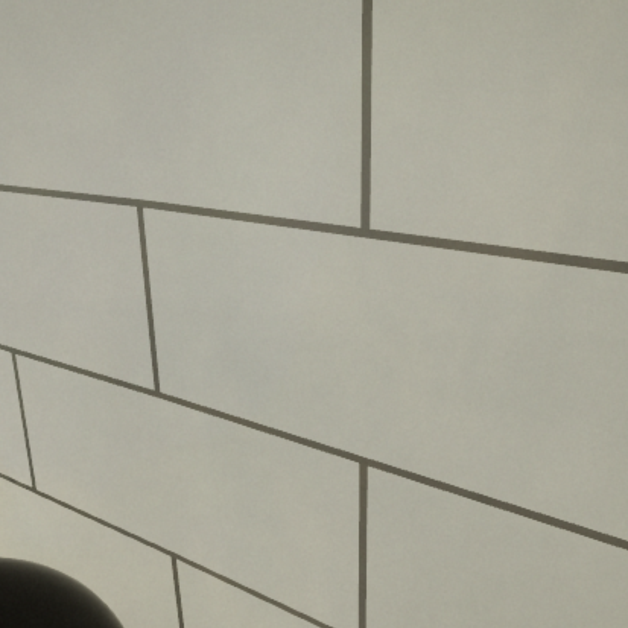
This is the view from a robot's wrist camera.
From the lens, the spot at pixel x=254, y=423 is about 137 mm away.
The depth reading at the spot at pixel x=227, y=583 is 153 mm.
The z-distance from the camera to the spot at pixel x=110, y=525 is 175 mm.
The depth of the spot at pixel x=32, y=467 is 190 mm.
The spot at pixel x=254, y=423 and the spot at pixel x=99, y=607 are 39 mm apart.
